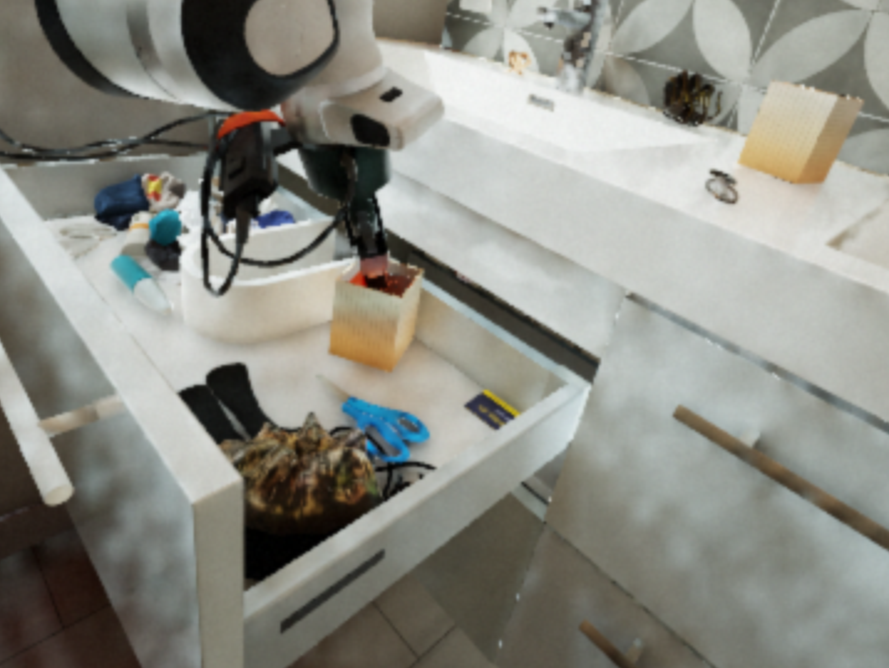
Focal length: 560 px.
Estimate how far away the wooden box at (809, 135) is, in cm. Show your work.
True span ~ 8.7 cm
Endpoints: (757, 114), (840, 148)
Span in the image = sqrt((840 - 757)**2 + (148 - 114)**2) = 90 px
Depth = focal length * true span / span in the image = 560 * 8.7 / 90 = 54.1 cm
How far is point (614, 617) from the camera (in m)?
0.481
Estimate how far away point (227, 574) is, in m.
0.219
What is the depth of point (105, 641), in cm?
85.8
